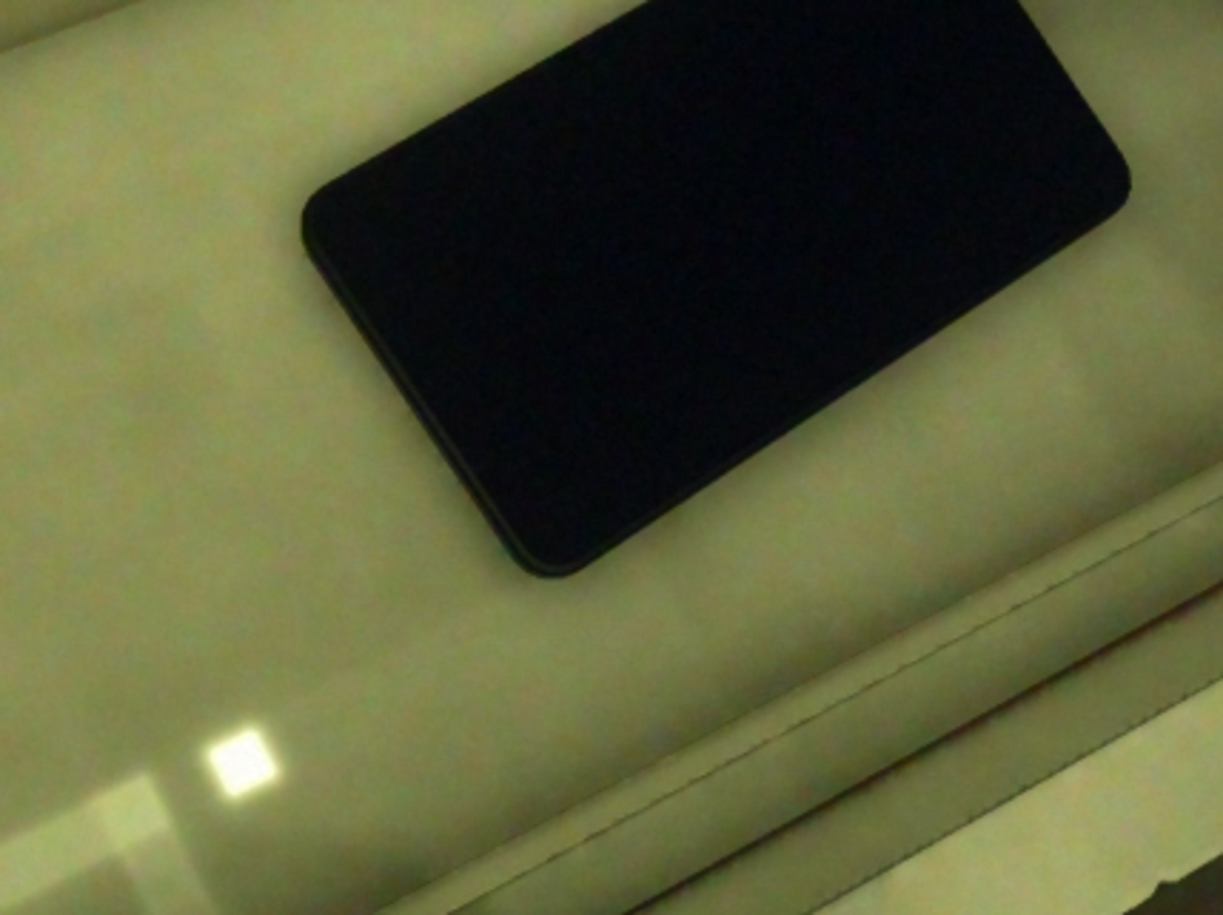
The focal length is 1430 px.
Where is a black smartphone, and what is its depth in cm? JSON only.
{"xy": [907, 121], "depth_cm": 28.9}
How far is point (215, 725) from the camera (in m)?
0.26
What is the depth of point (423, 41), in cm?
28.1
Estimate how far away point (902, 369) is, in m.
0.29
